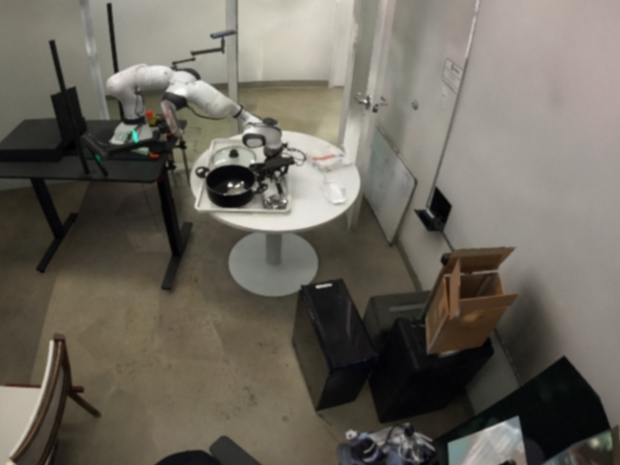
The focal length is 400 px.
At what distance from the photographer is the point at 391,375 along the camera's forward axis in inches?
65.72

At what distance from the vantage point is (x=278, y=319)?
228.1 centimetres

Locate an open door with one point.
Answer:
(363, 65)

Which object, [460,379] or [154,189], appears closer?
[460,379]

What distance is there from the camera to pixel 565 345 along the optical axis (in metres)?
1.23

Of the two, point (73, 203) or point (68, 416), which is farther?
point (73, 203)

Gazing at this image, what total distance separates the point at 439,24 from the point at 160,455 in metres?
2.61

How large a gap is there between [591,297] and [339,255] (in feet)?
5.77

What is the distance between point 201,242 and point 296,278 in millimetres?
713

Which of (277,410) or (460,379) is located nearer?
(460,379)

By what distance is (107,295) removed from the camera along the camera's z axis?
7.434ft

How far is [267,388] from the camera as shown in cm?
195.5

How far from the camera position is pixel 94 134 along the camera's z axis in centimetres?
203.2

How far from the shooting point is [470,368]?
1.55 metres

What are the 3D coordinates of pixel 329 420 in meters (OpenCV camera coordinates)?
(0.109, 0.934, 1.854)

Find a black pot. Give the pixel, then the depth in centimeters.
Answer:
[214, 181], 196.4 centimeters

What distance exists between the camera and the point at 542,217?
1352 mm

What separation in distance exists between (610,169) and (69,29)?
315.1cm

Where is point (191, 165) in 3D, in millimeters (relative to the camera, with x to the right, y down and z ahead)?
(-1005, -575, 3293)
